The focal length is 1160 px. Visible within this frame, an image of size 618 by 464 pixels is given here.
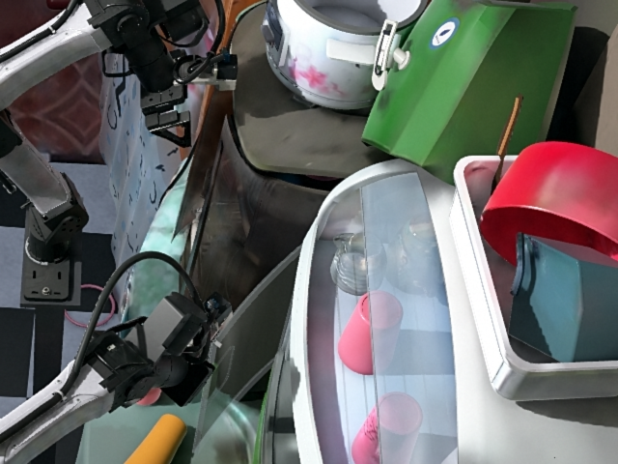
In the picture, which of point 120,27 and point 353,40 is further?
point 353,40

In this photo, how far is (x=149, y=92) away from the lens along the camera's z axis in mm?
1678

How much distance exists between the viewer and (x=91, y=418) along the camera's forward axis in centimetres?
135.3

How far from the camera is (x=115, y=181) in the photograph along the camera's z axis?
11.181 feet

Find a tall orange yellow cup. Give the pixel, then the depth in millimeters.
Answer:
(167, 434), 2030 millimeters

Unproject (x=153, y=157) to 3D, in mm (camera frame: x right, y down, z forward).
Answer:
(-380, -182, 2837)

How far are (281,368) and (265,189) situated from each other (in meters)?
0.361

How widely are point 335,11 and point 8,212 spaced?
1756 millimetres

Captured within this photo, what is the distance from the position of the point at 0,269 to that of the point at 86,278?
0.236 metres

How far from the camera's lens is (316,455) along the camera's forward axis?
1461 millimetres

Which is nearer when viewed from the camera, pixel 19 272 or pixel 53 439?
pixel 53 439

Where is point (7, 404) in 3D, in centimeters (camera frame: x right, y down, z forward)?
(-77.5, 44.3, 299.0)

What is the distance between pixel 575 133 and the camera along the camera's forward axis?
5.577ft

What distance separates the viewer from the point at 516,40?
5.017ft

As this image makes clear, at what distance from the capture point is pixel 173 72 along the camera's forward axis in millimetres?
1651

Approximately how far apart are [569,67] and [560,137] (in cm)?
10.6

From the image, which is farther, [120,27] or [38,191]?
[38,191]

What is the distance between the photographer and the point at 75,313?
3.197 m
